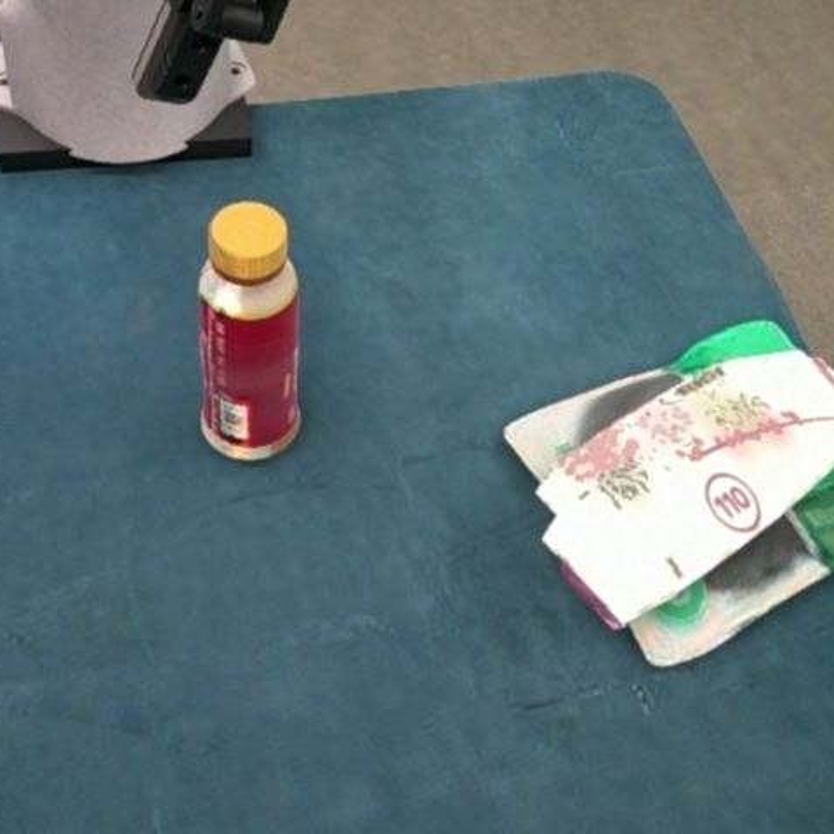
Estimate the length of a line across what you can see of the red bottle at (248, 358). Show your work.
Real size: about 5.2 cm
Endpoints: (201, 359), (298, 357)
Size in the image = sqrt((298 - 201)^2 + (359 - 357)^2) = 97 px
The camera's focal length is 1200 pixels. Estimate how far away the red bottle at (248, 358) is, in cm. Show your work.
Depth = focal length * real size / size in the image = 1200 * 5.2 / 97 = 64.3 cm
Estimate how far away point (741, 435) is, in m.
0.686
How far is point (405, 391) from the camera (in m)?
0.744
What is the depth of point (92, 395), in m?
0.716
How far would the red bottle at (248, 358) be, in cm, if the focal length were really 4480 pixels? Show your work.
Depth = focal length * real size / size in the image = 4480 * 5.2 / 97 = 240.2 cm
